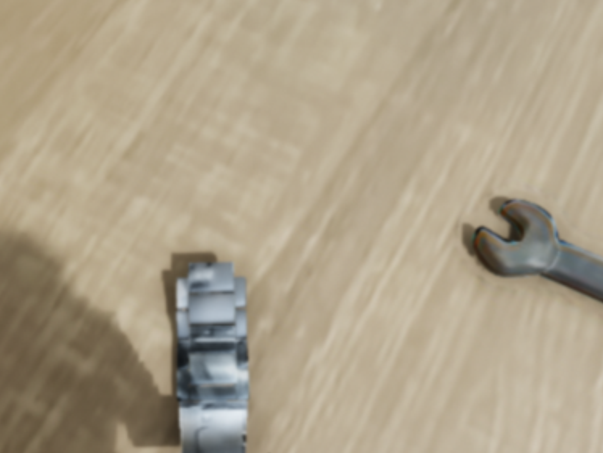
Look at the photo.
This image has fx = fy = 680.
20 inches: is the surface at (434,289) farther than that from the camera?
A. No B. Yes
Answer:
A.
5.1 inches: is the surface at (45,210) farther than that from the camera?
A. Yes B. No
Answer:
A.
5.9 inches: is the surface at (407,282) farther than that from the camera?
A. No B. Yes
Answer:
B.
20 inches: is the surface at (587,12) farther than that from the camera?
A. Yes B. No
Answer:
B.
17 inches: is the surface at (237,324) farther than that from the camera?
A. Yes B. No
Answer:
B.
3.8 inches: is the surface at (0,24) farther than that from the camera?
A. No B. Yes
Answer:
B.
